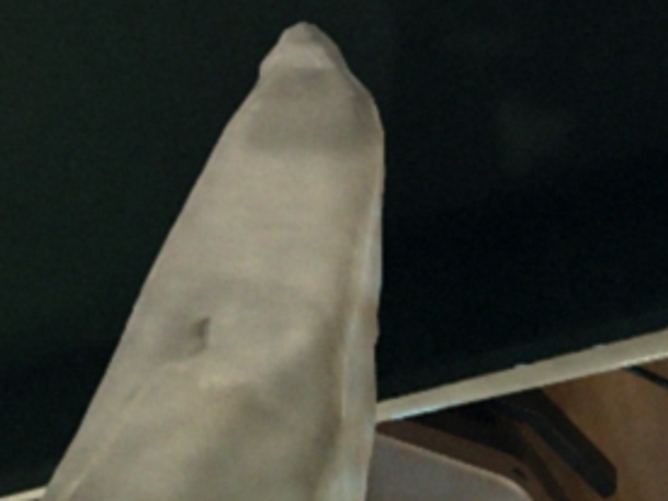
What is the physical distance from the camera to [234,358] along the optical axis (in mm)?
85

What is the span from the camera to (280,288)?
9.0 cm

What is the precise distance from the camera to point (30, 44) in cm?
17.0

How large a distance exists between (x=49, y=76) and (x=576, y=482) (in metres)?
1.09

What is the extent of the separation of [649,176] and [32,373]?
76 millimetres

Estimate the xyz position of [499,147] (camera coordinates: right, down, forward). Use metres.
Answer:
(0.017, -0.011, 0.170)

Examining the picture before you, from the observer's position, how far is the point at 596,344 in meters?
0.16

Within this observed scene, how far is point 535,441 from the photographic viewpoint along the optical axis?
3.974ft

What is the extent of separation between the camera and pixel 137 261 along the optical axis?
0.18m

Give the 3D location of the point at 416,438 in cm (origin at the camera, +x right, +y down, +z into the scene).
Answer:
(4.6, 10.5, 89.8)

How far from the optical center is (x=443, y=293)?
172 mm

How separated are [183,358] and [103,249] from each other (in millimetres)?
99

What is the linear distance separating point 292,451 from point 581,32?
9.2 centimetres

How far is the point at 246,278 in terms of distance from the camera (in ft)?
0.30

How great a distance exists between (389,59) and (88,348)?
0.05 meters

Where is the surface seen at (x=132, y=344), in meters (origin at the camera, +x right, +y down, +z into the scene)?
(-0.011, 0.005, 0.086)

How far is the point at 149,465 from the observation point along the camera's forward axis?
0.259ft
